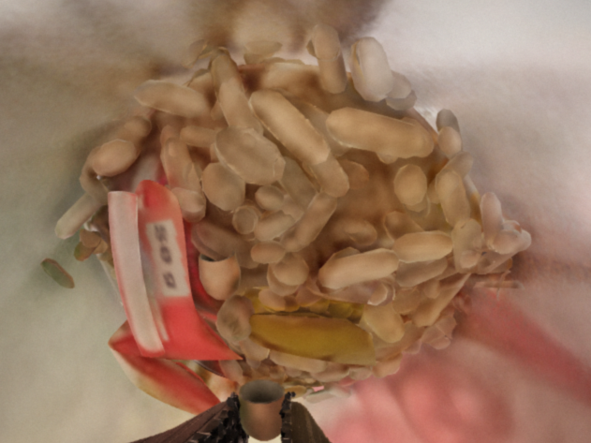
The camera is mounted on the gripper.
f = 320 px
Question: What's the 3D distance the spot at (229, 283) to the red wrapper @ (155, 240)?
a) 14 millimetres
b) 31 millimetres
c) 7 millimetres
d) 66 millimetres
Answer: b)

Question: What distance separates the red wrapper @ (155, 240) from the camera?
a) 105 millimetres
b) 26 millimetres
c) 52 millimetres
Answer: a)

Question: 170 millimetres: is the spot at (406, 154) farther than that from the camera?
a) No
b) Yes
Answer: a)

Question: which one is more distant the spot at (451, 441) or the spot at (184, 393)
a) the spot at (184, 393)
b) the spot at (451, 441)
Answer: a)

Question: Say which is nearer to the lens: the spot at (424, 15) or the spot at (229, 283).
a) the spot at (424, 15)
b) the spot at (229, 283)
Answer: a)

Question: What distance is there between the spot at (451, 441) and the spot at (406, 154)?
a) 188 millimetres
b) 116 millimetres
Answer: b)

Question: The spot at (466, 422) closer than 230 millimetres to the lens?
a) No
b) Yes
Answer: b)

